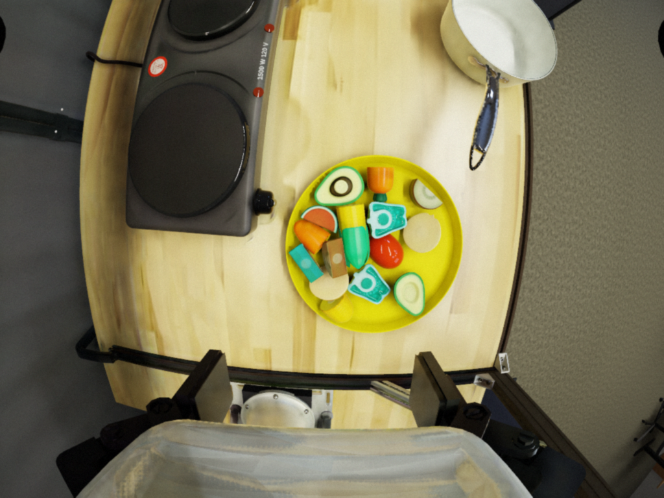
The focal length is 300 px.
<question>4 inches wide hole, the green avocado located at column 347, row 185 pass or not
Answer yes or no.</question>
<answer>Yes</answer>
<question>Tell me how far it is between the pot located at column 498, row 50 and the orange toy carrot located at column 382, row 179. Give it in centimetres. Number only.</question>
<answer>31.9</answer>
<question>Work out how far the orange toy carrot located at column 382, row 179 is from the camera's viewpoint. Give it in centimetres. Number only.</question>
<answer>36.4</answer>
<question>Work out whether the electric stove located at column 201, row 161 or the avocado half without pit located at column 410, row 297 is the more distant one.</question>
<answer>avocado half without pit</answer>
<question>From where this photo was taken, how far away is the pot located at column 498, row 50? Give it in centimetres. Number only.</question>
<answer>36.1</answer>
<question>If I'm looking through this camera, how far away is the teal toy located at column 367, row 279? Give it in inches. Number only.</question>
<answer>15.8</answer>
